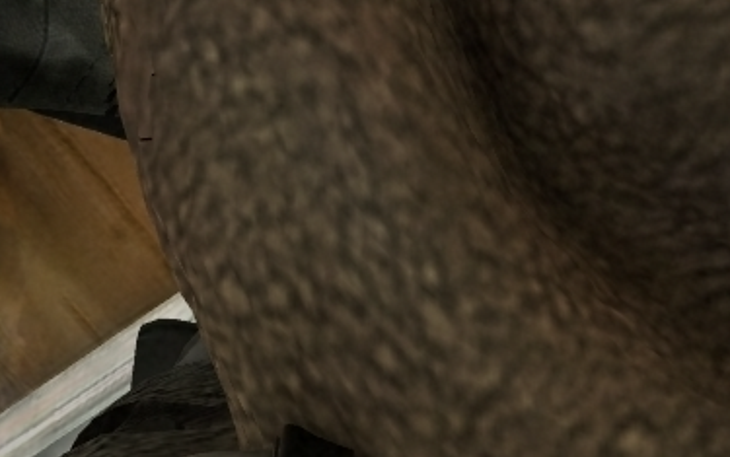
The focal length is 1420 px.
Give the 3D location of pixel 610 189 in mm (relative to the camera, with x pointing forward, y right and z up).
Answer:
(140, 24, 4)

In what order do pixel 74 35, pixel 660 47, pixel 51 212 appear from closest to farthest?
pixel 660 47 < pixel 74 35 < pixel 51 212

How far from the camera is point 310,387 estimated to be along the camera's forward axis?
0.132 metres

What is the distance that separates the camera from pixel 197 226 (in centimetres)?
14.5

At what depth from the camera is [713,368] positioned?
138 mm

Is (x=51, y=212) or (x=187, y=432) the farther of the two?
(x=51, y=212)

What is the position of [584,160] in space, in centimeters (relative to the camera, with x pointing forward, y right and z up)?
(14.0, 2.2, 0.7)

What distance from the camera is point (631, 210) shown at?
0.462ft

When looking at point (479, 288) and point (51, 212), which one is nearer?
point (479, 288)

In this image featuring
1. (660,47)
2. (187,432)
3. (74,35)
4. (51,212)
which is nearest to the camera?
(660,47)

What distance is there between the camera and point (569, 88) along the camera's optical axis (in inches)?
5.29

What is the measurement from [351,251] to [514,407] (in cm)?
2.0

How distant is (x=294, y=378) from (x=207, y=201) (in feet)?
0.070

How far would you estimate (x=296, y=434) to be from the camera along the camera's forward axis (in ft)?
0.435

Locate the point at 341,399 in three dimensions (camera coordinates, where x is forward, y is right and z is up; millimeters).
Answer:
(129, -2, -16)

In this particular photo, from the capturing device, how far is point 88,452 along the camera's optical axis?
26.9 cm

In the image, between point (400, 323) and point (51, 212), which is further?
point (51, 212)

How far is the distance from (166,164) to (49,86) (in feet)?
2.525

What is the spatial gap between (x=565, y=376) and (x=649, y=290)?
0.061 ft

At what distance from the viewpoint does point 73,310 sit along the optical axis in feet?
4.981

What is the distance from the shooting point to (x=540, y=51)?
13.5 cm

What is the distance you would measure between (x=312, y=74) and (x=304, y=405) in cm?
3.1
